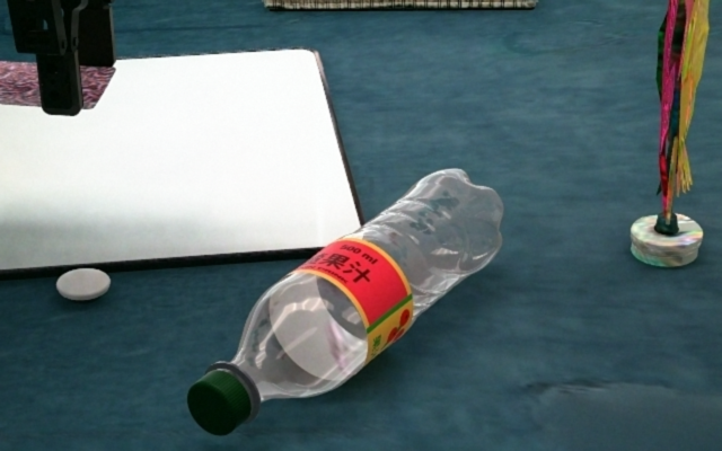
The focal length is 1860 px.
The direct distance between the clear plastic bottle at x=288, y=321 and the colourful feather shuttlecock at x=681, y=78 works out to 27.1 centimeters.
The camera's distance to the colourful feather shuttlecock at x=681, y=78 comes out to 102.9 centimeters.
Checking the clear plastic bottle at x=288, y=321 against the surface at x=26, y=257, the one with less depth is the clear plastic bottle at x=288, y=321.
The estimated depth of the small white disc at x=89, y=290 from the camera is 103.7 centimeters.
